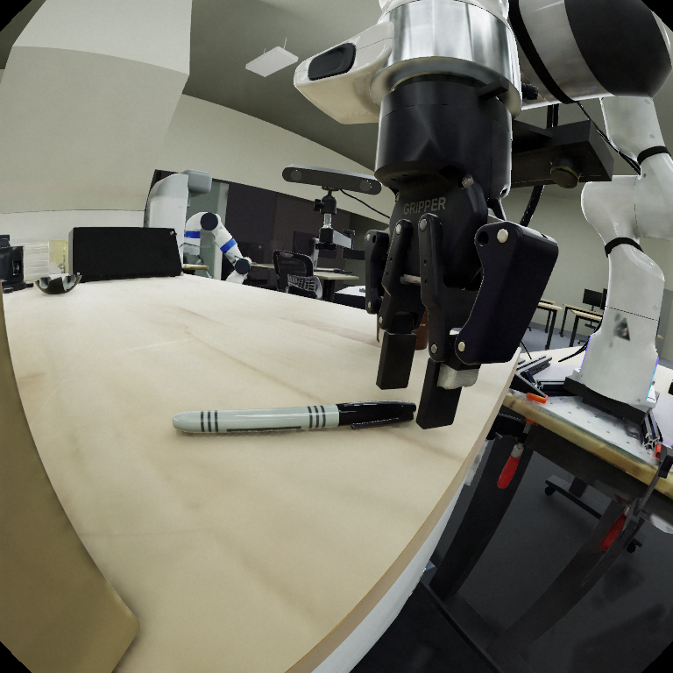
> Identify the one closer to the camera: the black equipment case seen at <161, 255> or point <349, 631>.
point <349, 631>
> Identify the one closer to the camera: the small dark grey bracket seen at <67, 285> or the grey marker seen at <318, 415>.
the grey marker
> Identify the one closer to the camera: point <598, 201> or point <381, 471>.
point <381, 471>
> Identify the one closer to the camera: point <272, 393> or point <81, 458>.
point <81, 458>
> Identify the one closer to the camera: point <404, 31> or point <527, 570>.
point <404, 31>
